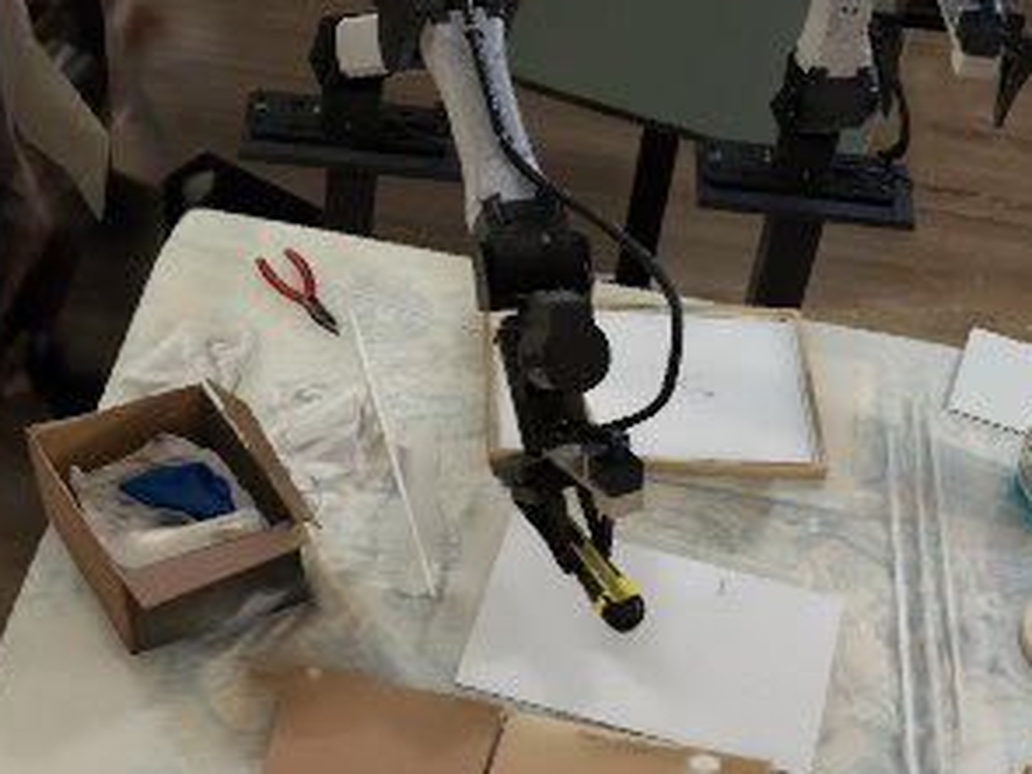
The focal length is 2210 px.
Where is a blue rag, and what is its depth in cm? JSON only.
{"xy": [176, 478], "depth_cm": 178.9}
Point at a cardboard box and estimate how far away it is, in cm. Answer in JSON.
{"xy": [152, 607], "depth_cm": 171.6}
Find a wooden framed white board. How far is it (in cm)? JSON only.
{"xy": [816, 467], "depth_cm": 197.3}
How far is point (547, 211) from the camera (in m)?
1.749
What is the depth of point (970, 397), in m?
2.086
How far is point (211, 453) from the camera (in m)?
1.835
